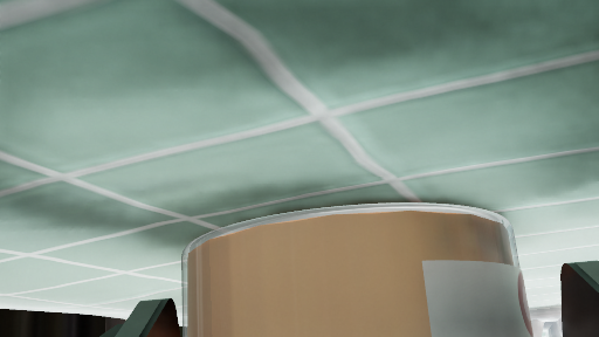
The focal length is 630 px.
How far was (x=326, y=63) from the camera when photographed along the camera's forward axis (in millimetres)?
72

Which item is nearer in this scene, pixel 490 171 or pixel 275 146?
pixel 275 146

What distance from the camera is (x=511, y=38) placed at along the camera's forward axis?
6.9 cm

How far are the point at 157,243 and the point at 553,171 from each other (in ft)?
0.305

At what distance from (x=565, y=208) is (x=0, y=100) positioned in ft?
0.406

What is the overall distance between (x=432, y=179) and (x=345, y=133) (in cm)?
3.4

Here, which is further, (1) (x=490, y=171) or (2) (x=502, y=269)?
(2) (x=502, y=269)

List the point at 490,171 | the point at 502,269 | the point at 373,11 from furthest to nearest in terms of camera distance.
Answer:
1. the point at 502,269
2. the point at 490,171
3. the point at 373,11

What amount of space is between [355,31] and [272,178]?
5.1cm

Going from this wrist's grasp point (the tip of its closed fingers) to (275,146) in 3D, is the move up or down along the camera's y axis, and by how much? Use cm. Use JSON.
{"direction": "up", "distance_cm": 3.6}

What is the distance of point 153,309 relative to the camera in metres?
0.133

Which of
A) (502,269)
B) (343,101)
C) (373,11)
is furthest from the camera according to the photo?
(502,269)

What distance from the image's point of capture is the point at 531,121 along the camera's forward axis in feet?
0.308

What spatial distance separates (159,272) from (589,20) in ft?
0.498

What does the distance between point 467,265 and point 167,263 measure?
0.288 feet

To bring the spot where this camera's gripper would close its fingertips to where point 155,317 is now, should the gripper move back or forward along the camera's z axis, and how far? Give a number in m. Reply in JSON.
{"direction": "back", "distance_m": 0.018}

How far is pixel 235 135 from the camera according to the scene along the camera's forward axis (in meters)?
0.091

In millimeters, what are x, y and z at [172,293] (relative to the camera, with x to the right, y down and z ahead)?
(-46, 45, 228)

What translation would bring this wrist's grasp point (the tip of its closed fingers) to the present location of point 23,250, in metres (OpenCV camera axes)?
(-0.080, -0.013, 0.002)

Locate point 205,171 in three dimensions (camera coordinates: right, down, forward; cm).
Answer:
(-1.6, 0.0, 10.6)

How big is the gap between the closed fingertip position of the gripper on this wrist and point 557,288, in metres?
0.214

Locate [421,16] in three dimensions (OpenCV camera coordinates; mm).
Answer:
(12, -15, 64)

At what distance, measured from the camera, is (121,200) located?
11.9 centimetres

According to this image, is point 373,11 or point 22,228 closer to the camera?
point 373,11

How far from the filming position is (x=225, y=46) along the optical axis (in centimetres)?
6.7

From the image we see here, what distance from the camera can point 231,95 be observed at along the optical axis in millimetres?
78

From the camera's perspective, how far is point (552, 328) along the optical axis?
546 millimetres
